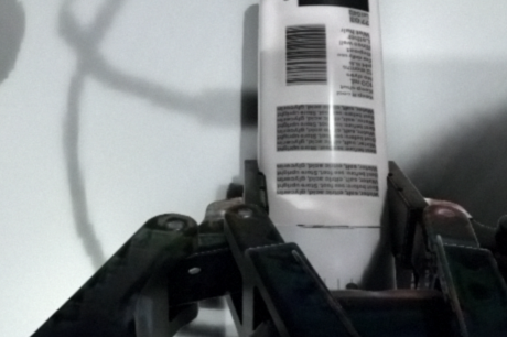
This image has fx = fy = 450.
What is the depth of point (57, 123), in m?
0.178
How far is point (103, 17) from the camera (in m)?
0.189
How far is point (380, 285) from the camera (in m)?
0.140
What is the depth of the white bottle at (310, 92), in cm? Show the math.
Real size ≈ 4.5 cm
Endpoints: (258, 94), (384, 91)
Size in the image = sqrt((384 - 258)^2 + (94 - 91)^2) = 126 px
Distance from the camera = focal length * real size / size in the image = 450 * 4.5 / 126 = 16.1 cm
